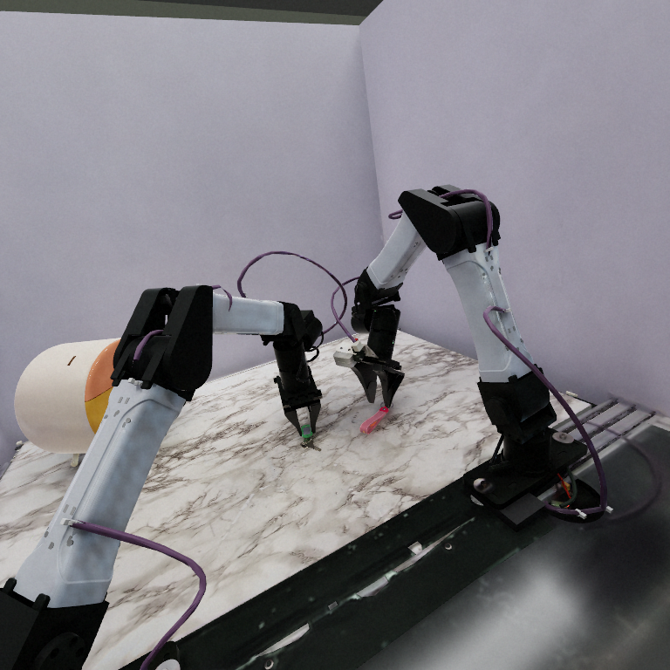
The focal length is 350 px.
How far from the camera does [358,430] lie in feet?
2.37

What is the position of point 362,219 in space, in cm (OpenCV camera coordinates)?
(9.4, -39.4, 119.9)

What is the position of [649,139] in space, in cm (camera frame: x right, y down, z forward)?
(48.7, -30.3, 54.4)

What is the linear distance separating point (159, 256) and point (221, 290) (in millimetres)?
187

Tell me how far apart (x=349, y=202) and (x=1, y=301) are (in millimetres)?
977

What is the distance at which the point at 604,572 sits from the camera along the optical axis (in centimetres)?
39.9

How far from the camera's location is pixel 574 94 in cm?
61.4

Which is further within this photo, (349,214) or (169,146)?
(349,214)

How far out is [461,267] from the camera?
0.50 m

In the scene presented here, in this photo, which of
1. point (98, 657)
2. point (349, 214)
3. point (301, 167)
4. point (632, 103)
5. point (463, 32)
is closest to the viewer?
point (98, 657)

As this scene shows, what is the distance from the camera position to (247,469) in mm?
663

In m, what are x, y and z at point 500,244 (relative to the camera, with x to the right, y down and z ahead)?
(0.391, -0.214, 0.832)

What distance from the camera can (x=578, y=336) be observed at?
72.8 cm

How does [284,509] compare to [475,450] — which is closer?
[284,509]

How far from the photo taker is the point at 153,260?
0.96 meters

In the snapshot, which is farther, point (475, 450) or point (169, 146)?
point (169, 146)

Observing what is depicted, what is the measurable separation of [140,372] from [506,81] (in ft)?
2.80

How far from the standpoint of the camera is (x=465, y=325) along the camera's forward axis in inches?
39.67

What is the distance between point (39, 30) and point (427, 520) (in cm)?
124.0

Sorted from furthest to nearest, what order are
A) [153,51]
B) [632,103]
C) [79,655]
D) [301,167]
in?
[301,167] > [153,51] > [632,103] > [79,655]

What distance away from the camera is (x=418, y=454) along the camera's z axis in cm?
62.9

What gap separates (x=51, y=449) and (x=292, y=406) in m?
0.50

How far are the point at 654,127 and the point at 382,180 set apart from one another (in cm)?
73.4
